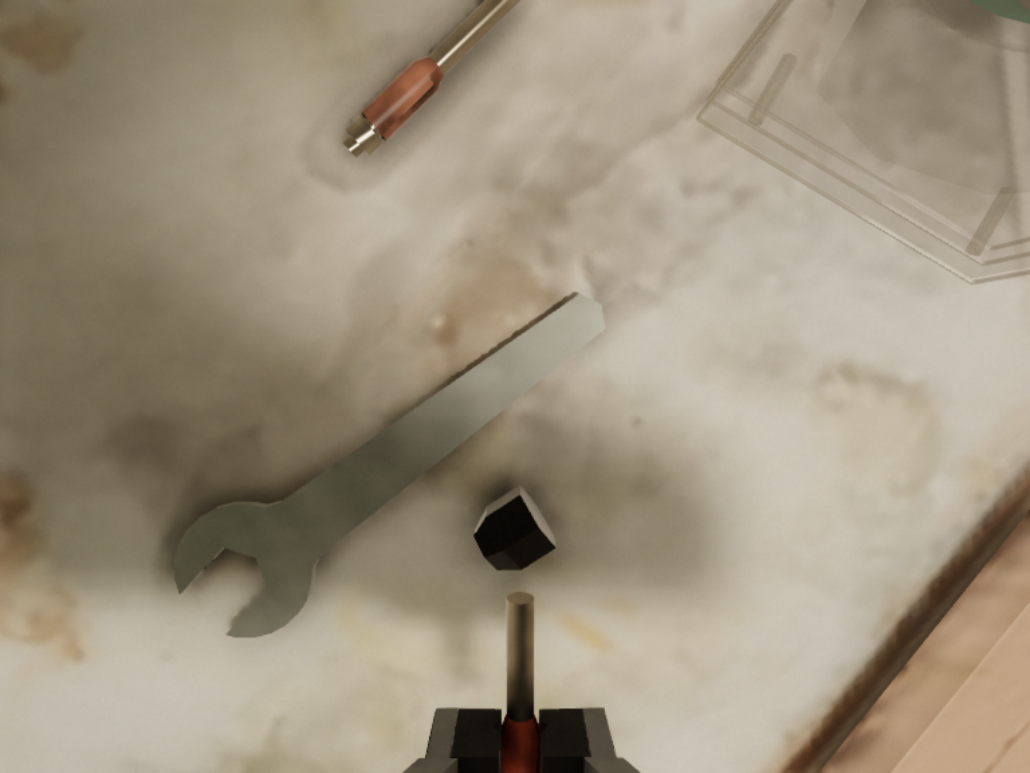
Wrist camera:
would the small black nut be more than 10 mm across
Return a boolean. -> true
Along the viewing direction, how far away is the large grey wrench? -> About 162 mm.
